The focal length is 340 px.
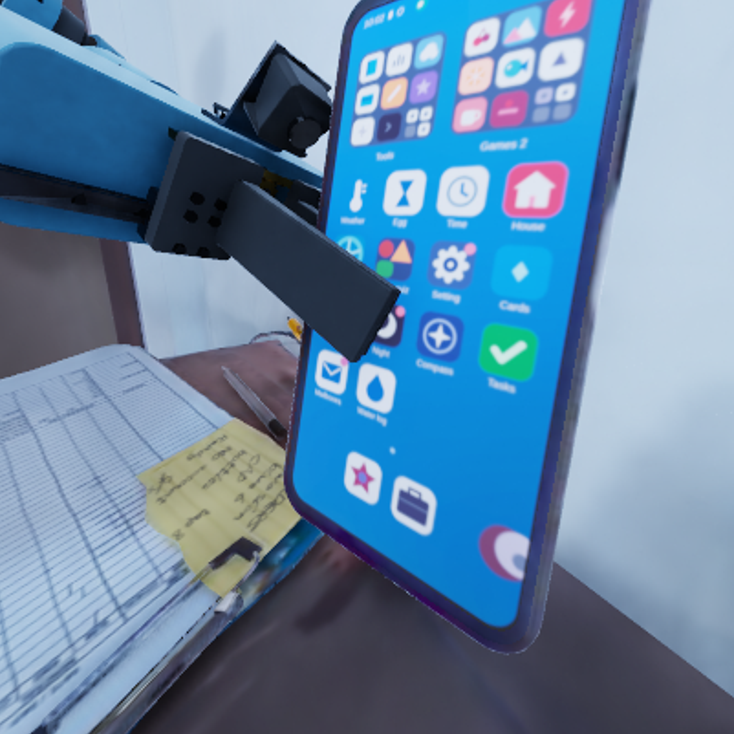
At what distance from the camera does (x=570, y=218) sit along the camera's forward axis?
64 millimetres

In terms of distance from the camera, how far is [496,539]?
86mm

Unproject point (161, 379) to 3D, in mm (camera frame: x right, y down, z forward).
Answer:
(-192, 5, 344)

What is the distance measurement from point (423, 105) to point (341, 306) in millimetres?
58

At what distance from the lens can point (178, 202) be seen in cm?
9.9

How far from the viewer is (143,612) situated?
0.180 metres

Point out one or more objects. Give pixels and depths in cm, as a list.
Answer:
- smartphone (423,442): 9.3 cm

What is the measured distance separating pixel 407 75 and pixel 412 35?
1.1cm

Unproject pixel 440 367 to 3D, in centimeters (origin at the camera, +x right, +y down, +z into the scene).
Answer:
(1.9, -0.1, 8.7)

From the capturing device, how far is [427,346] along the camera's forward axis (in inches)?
3.46

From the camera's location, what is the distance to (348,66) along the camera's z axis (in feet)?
0.288

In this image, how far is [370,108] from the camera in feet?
0.282

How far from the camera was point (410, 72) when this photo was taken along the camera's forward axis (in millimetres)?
77

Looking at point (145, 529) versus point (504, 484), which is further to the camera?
point (145, 529)

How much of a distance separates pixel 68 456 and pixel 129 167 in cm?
24.5

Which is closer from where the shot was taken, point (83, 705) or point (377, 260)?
point (377, 260)

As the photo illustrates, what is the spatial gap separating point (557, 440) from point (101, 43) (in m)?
0.344

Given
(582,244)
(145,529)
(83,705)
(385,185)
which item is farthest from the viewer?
(145,529)
